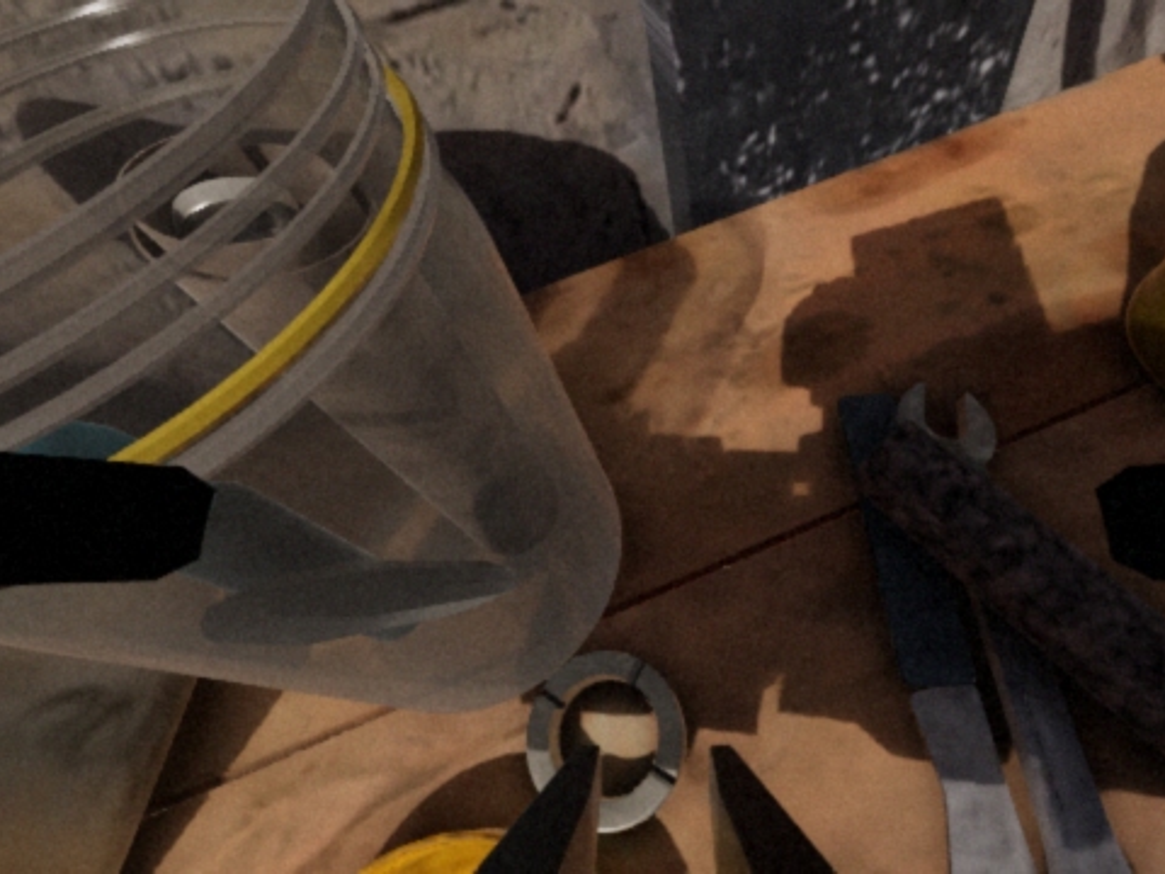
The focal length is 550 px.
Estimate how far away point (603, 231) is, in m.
0.346
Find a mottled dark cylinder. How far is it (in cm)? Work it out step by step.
Location: (947, 498)
Edge pixels: (1053, 662), (1118, 581)
Apparent size = sqrt((1118 - 1053)^2 + (662 - 581)^2) = 104 px
Physical size: about 2.3 cm
Depth = focal length * physical size / apparent size = 550 * 2.3 / 104 = 12.2 cm
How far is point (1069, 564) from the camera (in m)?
0.123
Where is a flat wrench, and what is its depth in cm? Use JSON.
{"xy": [933, 656], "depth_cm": 14.1}
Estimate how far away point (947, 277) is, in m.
0.209
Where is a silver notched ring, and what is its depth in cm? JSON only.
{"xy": [607, 661], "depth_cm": 14.6}
